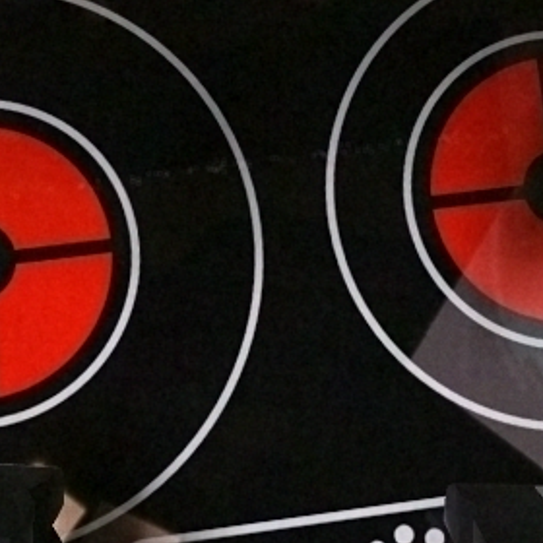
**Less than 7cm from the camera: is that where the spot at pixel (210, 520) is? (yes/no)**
no

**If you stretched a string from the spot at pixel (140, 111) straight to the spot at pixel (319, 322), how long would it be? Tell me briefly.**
Around 5.3cm, point to point.

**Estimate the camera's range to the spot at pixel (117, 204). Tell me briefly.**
About 12.6cm from the camera.

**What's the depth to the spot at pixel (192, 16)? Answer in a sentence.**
I'd estimate 12.2cm.

